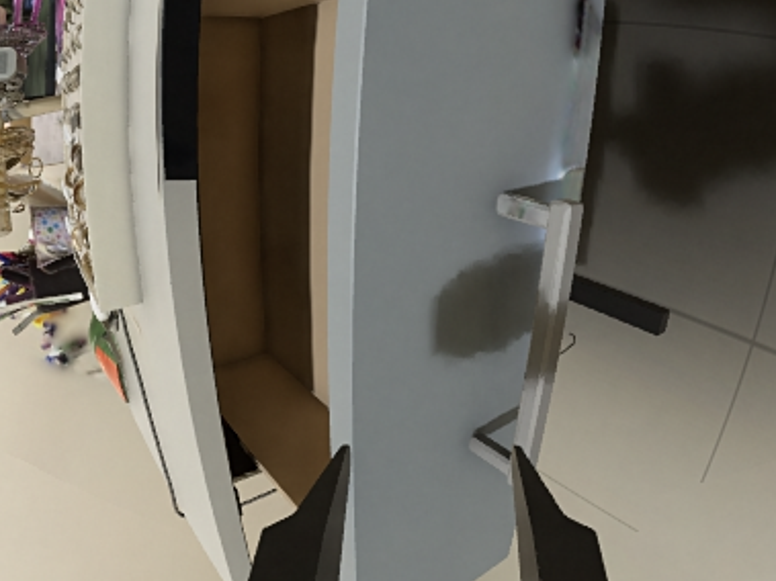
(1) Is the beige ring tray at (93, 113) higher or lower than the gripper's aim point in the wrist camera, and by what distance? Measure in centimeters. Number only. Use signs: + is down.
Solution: -7.2
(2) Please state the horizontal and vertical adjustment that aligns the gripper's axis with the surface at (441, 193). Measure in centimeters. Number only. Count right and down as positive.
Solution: [+0.3, -4.3]
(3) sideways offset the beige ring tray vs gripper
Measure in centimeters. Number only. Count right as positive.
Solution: -20.1
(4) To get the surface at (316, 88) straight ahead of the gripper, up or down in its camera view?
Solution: up
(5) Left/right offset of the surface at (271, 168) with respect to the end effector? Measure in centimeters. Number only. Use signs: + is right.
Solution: -13.2
